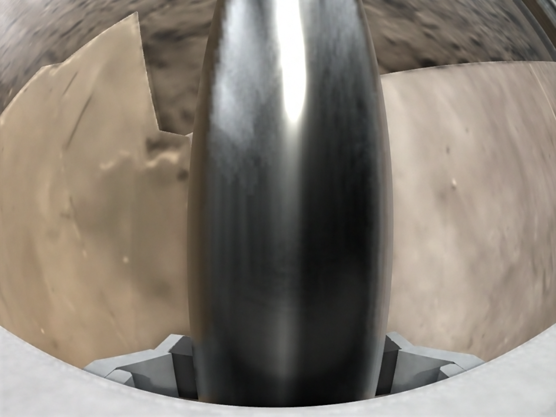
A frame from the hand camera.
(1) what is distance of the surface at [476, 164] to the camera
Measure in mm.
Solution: 107 millimetres.
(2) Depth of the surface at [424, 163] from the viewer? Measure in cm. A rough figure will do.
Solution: 11 centimetres.
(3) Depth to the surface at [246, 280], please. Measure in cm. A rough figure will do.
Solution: 4 centimetres.
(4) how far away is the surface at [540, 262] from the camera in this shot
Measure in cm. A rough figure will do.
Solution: 10 centimetres.
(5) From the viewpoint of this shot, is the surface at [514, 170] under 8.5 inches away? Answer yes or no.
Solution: Yes.
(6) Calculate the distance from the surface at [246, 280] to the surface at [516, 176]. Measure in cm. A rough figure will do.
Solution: 18 centimetres.
